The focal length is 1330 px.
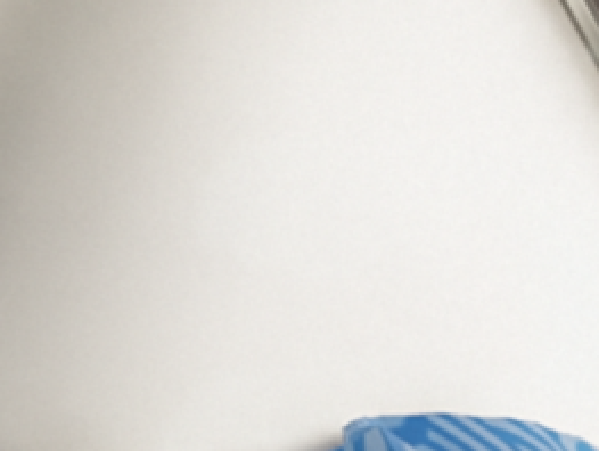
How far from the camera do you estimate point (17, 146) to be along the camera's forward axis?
228 mm

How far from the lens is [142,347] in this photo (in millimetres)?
231

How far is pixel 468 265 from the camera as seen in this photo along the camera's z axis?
0.966ft

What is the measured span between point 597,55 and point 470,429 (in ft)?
0.43

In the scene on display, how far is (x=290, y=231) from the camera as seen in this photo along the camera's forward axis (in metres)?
0.26

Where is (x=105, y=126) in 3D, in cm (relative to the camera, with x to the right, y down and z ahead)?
(-3.5, -1.8, 24.2)

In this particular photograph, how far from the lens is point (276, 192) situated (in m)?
0.27

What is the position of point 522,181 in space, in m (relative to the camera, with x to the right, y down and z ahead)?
(0.052, -0.010, 0.318)

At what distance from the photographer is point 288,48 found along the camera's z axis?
0.28 metres

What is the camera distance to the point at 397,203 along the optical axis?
286 millimetres

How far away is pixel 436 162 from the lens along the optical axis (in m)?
0.30

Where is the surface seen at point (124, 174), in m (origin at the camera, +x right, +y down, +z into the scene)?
(-0.032, -0.009, 0.241)

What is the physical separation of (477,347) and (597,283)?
0.05 m

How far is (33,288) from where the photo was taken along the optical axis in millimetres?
220
